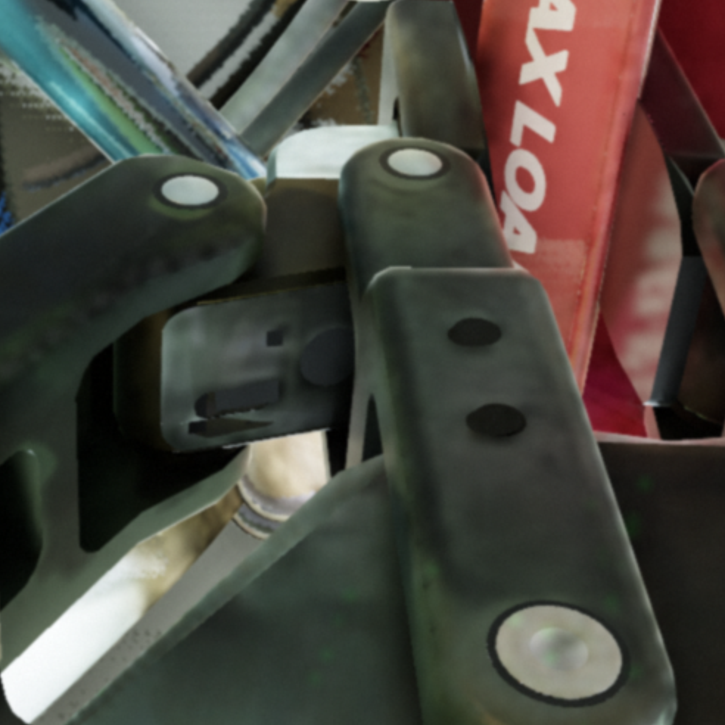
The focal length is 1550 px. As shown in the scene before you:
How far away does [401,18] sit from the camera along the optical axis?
0.16m

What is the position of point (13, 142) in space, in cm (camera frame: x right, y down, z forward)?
(-4.9, -3.1, 21.4)

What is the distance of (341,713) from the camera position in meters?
0.08

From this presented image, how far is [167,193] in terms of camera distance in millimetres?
117

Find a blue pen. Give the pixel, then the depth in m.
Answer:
(12, 5), 0.163 m

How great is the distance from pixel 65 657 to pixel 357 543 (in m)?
0.09

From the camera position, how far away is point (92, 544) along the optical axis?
4.67 inches

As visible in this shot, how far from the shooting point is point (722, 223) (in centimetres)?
12.2

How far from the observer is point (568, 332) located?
0.16 metres

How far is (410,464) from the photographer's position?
0.288 feet

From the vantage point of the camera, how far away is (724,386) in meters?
0.13

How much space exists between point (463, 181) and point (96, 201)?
2.9 centimetres

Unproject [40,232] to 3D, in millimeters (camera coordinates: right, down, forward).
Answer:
(-23, -10, 112)

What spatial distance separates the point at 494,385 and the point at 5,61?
9.6cm
